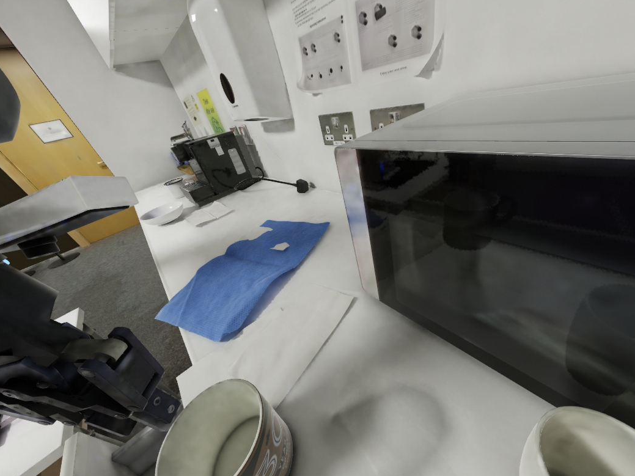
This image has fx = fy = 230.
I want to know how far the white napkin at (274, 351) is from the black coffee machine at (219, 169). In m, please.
0.944 meters
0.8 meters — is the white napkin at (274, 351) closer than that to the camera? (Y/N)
Y
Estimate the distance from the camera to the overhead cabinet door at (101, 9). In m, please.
0.910 meters
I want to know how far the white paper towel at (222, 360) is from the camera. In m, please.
0.372 meters
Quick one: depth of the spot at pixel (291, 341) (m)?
0.362 meters
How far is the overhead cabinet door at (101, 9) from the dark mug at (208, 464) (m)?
1.336 meters
